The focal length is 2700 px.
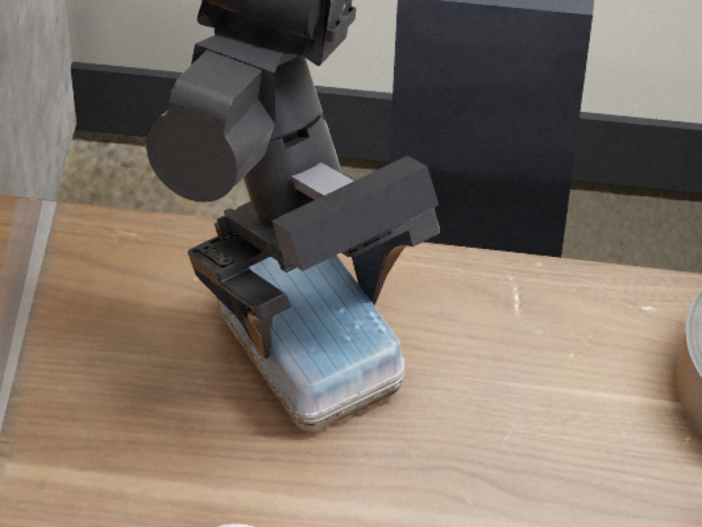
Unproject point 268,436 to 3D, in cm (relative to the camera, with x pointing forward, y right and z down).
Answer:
(167.7, -5.2, 10.8)

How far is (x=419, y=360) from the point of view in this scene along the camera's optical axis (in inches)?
67.64

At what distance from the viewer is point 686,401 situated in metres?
1.686

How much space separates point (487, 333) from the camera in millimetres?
1733

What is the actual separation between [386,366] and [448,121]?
0.400 metres

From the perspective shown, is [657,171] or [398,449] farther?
[657,171]

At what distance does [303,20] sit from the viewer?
150.5cm

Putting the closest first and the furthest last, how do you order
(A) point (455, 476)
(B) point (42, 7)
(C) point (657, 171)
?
(A) point (455, 476) → (B) point (42, 7) → (C) point (657, 171)

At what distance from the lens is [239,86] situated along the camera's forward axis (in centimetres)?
149.2

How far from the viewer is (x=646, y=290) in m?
1.759

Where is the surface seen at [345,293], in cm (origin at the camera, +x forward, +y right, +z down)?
(168.8, -0.3, 1.9)

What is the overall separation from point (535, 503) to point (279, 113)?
0.969 feet

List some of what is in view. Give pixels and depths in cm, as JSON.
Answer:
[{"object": "blue box", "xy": [347, 411], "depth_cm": 167.5}]

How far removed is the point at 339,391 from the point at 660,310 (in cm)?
23.2

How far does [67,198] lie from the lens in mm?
2976

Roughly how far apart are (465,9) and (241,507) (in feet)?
1.520

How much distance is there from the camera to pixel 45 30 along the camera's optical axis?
2.782 m

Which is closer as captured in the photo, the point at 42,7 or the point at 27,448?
the point at 27,448
